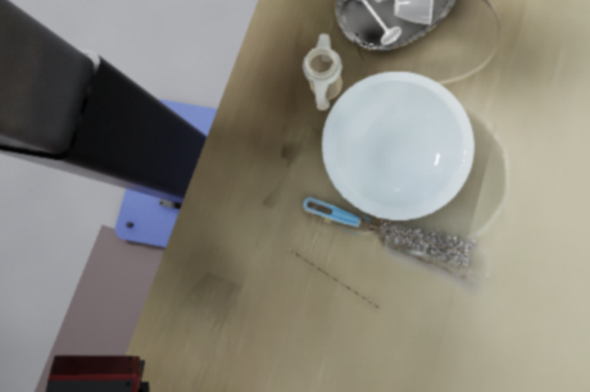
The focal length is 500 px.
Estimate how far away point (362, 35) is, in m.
0.77
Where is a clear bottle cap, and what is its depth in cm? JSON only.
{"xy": [408, 8], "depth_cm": 73.9}
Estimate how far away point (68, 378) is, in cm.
49.2
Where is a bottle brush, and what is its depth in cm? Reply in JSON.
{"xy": [341, 218], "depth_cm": 70.2}
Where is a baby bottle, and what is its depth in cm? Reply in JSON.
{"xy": [321, 81], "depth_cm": 67.0}
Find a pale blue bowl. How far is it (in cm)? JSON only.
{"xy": [385, 168], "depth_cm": 72.1}
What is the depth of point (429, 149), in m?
0.72
